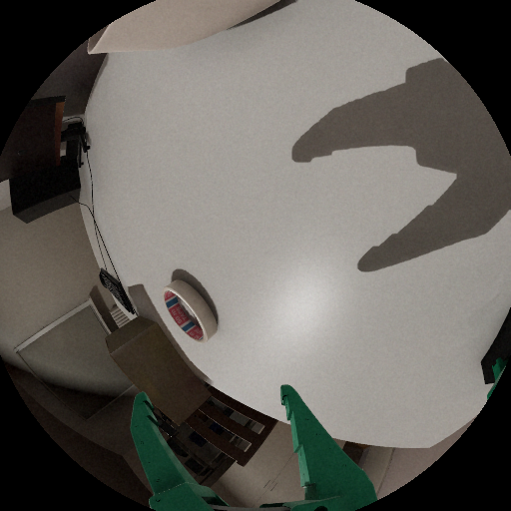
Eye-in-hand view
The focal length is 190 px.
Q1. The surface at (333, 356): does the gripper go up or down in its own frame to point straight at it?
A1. Down.

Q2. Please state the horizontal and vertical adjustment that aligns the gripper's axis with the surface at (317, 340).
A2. Right by 2.0 in; down by 0.5 in.

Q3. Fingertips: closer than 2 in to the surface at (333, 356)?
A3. No.

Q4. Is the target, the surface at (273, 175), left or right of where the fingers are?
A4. Right.

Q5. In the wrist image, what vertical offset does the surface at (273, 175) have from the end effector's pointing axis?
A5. Up by 4.4 in.

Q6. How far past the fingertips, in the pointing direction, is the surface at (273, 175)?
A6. Roughly 2.1 in.

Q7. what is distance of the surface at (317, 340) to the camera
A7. Roughly 5.5 in.

